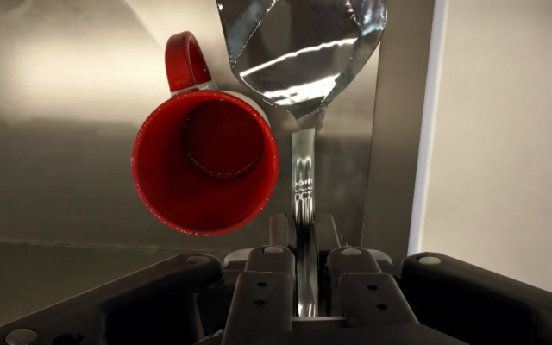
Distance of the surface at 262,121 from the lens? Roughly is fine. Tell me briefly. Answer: Roughly 36 cm from the viewpoint.
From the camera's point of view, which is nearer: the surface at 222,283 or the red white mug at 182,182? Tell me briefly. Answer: The surface at 222,283, it seems.
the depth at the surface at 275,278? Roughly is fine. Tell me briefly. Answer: I'd say 13 cm.
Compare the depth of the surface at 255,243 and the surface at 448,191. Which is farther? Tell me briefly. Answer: I'd go with the surface at 255,243.
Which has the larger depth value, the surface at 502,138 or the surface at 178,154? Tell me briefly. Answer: The surface at 178,154 is deeper.
